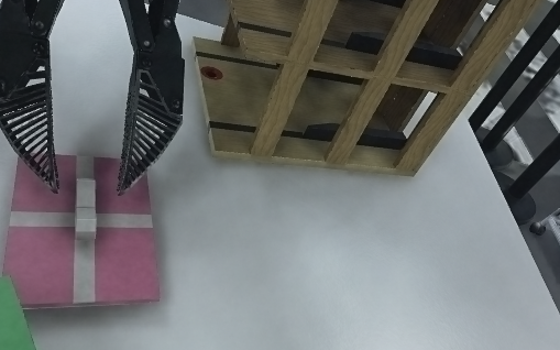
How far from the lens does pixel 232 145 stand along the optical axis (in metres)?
0.361

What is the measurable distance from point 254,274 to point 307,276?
0.117 feet

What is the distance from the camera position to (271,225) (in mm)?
327

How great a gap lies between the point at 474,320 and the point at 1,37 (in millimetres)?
326

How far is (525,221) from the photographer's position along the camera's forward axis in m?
1.877

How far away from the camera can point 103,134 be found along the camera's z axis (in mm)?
336

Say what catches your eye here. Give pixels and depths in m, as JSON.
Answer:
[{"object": "wooden slatted structure", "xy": [305, 97], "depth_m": 0.446}]

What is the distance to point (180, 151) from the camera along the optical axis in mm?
351

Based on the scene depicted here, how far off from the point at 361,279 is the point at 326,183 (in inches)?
3.51

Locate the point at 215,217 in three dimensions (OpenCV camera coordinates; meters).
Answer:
(-0.043, 0.028, 0.315)

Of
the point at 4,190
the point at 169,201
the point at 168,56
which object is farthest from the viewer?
the point at 169,201

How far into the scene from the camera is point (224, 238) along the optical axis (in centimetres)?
30.5

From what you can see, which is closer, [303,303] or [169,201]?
[303,303]

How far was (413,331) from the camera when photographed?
301mm

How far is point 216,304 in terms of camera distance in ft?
0.881

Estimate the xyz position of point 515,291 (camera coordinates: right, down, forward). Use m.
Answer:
(0.177, 0.088, 0.362)

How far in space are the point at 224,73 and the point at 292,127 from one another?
0.082 m

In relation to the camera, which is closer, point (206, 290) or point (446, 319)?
point (206, 290)
